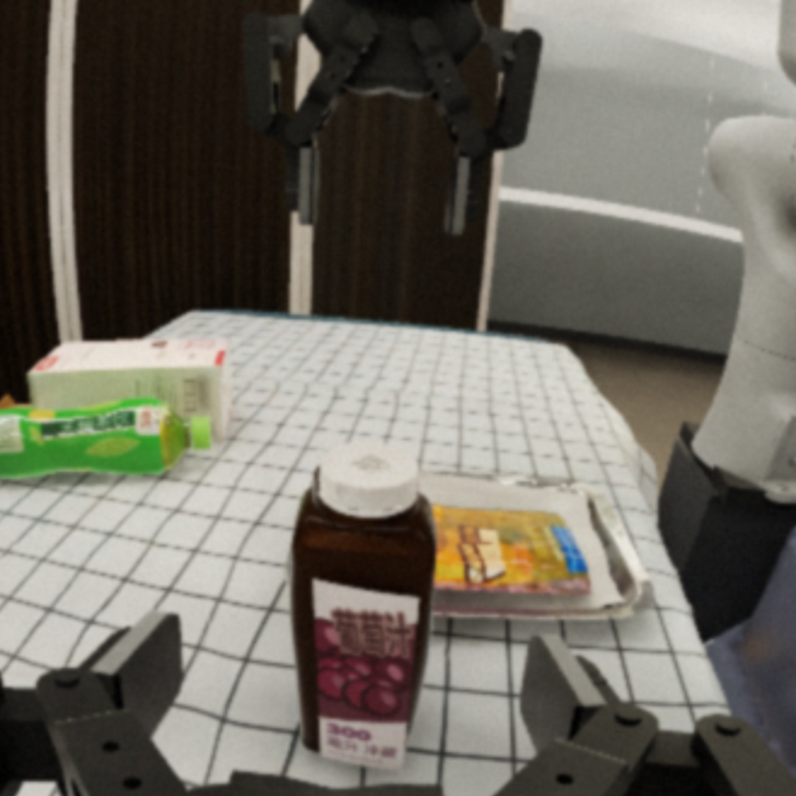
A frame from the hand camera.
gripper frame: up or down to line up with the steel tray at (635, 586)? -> Down.
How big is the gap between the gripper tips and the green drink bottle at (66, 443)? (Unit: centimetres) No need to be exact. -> About 44 cm.
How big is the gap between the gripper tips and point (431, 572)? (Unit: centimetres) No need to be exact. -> About 9 cm.
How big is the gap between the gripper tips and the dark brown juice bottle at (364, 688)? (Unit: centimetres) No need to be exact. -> About 12 cm.
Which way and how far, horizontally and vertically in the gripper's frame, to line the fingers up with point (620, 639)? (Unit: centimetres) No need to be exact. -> 17 cm right, 10 cm down.
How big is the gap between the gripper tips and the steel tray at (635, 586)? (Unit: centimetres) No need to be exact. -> About 31 cm.
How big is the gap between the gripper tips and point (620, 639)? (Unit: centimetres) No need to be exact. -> About 29 cm.
